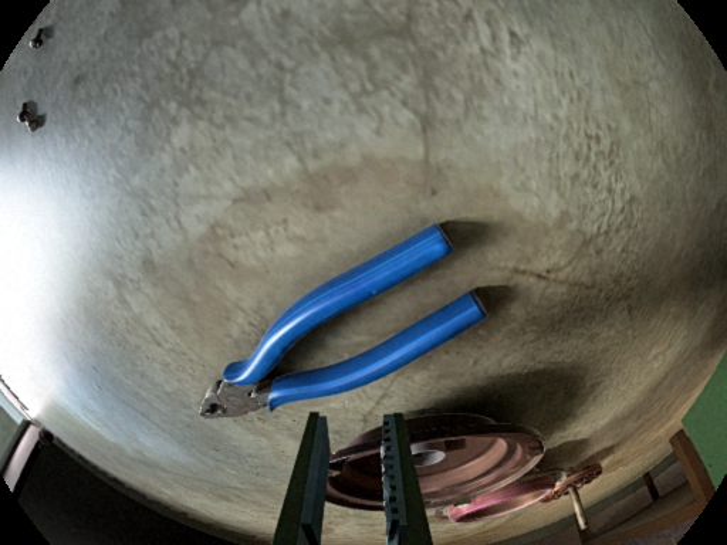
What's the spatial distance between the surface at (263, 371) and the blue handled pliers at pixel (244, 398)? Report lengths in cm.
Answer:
4.1
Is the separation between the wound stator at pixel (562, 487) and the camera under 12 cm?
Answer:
Nope
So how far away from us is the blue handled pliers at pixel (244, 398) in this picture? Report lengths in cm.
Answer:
15.7
